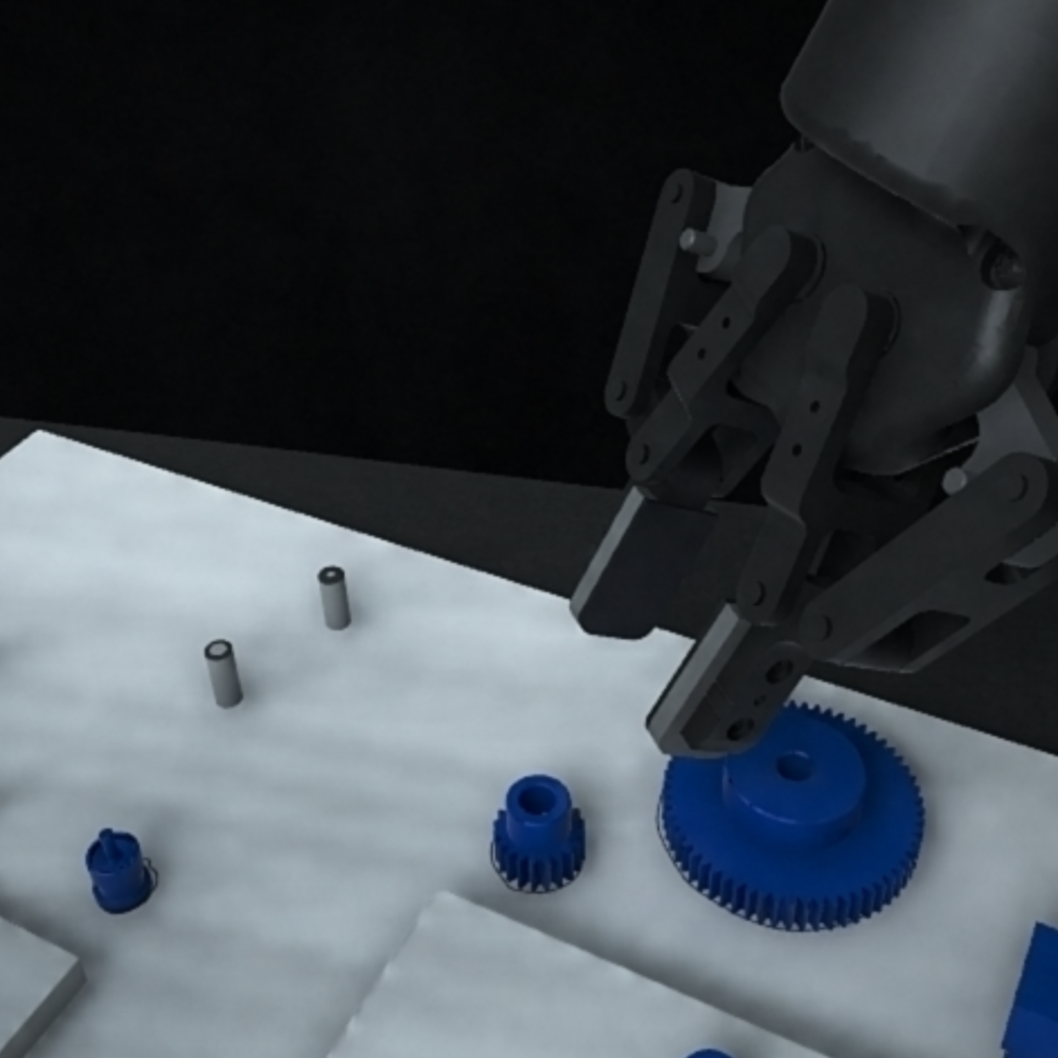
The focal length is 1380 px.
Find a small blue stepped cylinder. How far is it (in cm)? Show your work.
Pixel: (106, 870)
Opposite edges: (92, 878), (143, 861)
Apparent size = sqrt((143 - 92)^2 + (878 - 861)^2) = 54 px
Actual size ≈ 1.2 cm
Depth = focal length * actual size / apparent size = 1380 * 1.2 / 54 = 30.7 cm
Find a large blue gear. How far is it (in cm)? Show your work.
Pixel: (840, 856)
Opposite edges: (689, 876), (909, 772)
Apparent size = sqrt((909 - 689)^2 + (876 - 772)^2) = 243 px
Actual size ≈ 6.1 cm
Depth = focal length * actual size / apparent size = 1380 * 6.1 / 243 = 34.6 cm
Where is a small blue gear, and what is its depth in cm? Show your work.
Pixel: (532, 836)
Opposite edges: (539, 774), (539, 884)
Apparent size = 884 - 774 = 110 px
Actual size ≈ 2.6 cm
Depth = focal length * actual size / apparent size = 1380 * 2.6 / 110 = 32.6 cm
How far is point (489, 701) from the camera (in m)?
0.38
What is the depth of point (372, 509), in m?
0.46
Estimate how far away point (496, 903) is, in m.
0.33
